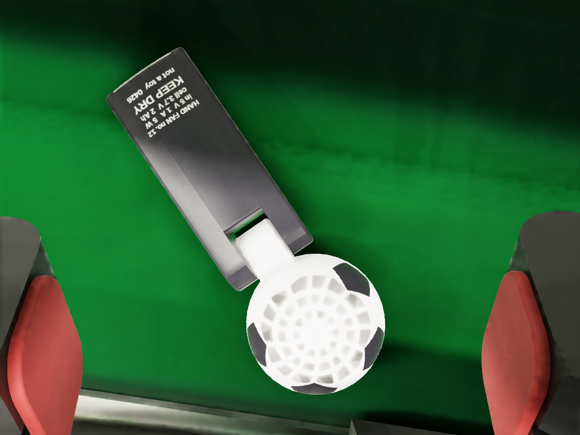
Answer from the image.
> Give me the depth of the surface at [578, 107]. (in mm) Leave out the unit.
298
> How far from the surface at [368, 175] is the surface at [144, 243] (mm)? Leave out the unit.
124
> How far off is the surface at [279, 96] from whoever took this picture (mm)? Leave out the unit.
295
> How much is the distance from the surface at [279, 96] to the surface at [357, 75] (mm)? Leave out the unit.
42
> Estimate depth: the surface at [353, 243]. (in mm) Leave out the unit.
299
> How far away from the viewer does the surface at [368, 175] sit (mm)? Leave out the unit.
298
